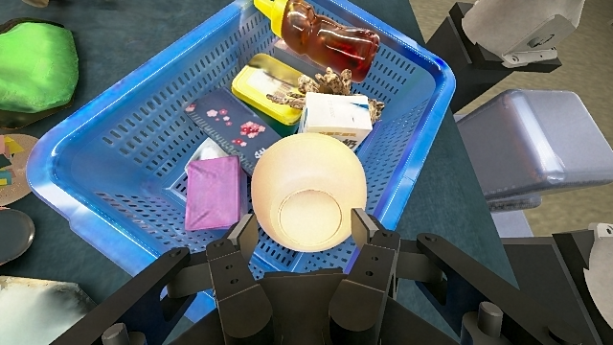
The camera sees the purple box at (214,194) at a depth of 19 centimeters.
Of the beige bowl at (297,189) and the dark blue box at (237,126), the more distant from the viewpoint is the dark blue box.
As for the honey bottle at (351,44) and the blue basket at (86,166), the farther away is the honey bottle.
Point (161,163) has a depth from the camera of 23 centimeters.
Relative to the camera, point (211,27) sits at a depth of 21 centimeters.
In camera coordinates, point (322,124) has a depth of 19 centimeters.
